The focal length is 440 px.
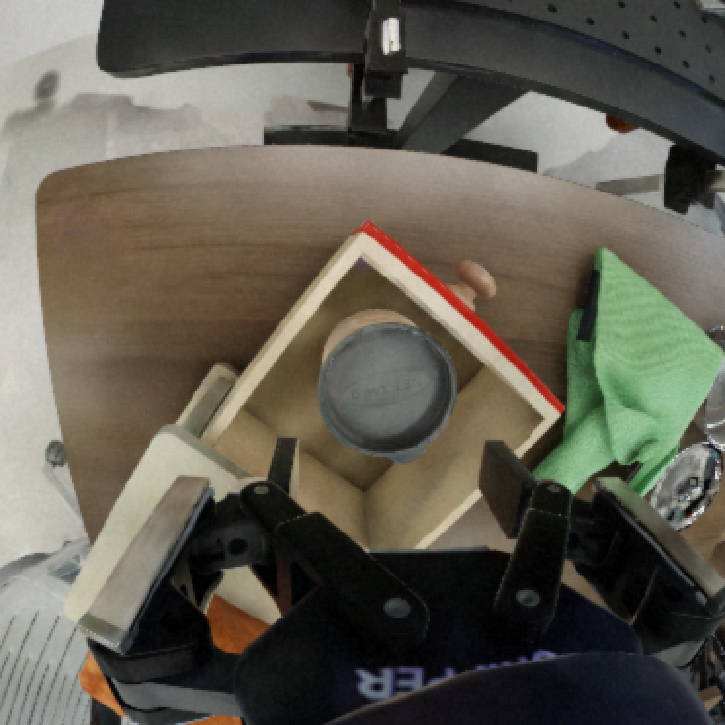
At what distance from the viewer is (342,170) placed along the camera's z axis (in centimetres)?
23.9

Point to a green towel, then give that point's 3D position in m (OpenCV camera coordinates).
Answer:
(639,391), at (0.178, 0.011, 0.244)

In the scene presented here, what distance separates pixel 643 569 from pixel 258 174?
254mm

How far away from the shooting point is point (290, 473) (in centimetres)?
12.7

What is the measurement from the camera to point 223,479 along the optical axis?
0.164 meters

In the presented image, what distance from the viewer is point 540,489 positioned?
0.119 meters

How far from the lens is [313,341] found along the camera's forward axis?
248 mm

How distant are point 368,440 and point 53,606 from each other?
0.697 m

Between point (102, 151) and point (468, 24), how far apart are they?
961mm

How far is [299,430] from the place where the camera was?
0.859 ft

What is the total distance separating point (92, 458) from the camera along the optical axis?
0.273 meters

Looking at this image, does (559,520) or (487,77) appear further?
(487,77)

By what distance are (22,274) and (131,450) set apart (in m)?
0.969

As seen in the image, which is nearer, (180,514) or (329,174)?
(180,514)

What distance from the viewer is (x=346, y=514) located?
0.772 feet

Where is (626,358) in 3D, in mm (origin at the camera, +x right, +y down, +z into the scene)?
(162, -9, 240)

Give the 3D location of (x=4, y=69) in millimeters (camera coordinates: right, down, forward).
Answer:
(-901, -855, 723)

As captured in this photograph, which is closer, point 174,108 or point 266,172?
point 266,172
